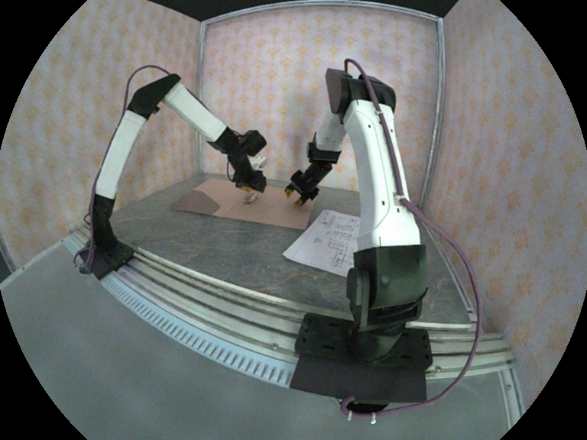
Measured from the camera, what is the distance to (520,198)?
0.250 meters

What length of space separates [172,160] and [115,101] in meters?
0.440

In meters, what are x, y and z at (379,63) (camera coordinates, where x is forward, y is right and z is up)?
(0.671, 0.374, 0.680)

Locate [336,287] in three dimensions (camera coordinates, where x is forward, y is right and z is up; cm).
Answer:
(37.0, 8.1, -12.7)

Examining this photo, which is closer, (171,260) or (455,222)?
(171,260)

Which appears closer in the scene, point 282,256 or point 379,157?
point 379,157

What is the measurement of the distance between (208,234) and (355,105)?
0.452 metres

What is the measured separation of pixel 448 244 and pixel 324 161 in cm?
51.3

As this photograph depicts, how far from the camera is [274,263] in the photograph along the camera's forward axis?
42.6 cm

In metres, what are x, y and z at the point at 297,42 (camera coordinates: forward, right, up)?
(0.716, 0.019, 0.823)

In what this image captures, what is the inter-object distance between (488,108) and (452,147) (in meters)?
0.261

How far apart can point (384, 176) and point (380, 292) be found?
12.3 cm

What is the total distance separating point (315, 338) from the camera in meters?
0.248

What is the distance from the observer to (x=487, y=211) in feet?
1.236

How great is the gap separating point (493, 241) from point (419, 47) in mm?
852

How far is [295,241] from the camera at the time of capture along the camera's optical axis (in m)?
0.512

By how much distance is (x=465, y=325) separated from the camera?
26.1cm

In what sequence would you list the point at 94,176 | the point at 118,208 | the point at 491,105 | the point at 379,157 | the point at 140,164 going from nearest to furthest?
1. the point at 379,157
2. the point at 491,105
3. the point at 94,176
4. the point at 118,208
5. the point at 140,164

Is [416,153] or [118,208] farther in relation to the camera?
[416,153]

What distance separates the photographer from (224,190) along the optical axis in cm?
78.4

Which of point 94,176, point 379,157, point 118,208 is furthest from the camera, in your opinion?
point 118,208

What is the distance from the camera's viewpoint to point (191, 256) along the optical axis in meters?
0.423

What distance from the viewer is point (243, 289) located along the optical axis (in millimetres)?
359
